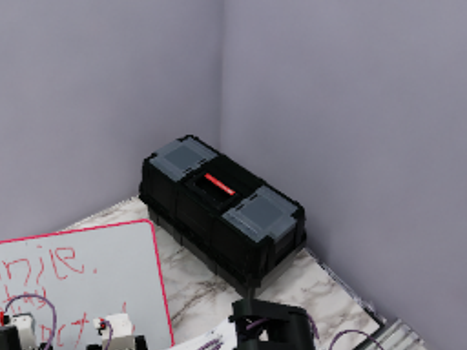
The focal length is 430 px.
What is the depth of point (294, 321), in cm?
55.3
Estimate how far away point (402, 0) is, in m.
0.634
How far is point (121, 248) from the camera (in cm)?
87.1
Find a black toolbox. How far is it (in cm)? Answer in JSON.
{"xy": [228, 216], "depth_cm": 93.3}
